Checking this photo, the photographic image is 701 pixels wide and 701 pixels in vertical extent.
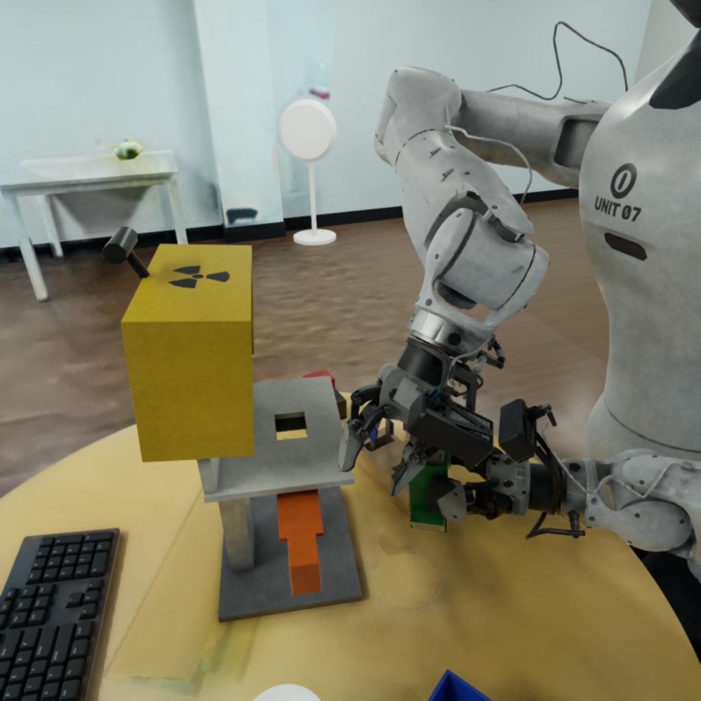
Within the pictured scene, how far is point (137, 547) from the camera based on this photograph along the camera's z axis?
2.481 feet

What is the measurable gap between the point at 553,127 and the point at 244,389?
1.905ft

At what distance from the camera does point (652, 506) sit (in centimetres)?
57.3

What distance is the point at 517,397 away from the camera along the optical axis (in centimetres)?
236.9

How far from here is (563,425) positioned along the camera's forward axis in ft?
7.173

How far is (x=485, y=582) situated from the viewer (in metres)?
0.697

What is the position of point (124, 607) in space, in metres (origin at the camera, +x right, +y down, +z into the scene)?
(-0.288, 0.328, 0.675)

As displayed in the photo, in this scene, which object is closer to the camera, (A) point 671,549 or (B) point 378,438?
(A) point 671,549

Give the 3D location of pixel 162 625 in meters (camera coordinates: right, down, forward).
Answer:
(-0.232, 0.339, 0.653)

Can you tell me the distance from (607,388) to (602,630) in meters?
0.322

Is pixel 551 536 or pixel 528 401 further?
pixel 528 401

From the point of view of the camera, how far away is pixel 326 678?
593 mm

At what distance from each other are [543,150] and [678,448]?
446 mm

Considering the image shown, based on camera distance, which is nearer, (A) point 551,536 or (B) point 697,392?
(B) point 697,392

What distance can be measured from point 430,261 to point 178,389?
0.870 feet

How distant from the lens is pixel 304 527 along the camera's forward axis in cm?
52.9

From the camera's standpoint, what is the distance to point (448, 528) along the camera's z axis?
2.547 feet
